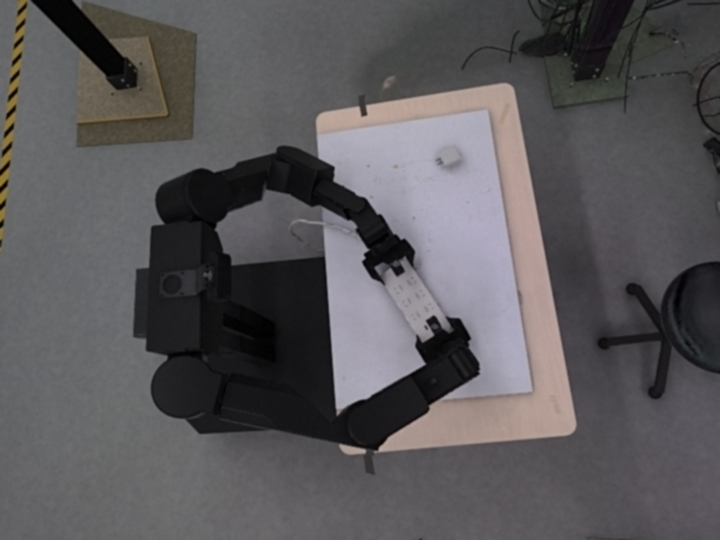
depth of the stool located at <699, 337>

~154 centimeters

I'd like the distance from the camera to pixel <597, 405>.

~202 centimeters

How far does pixel <659, 198> lie from the point of view of this shot?

~217 centimeters

Pixel <9, 307> and pixel <563, 514>: which of them is farther from the lens?

pixel <9, 307>

Distance from camera to pixel <571, 281>: does it exceed 400 centimeters?

nope

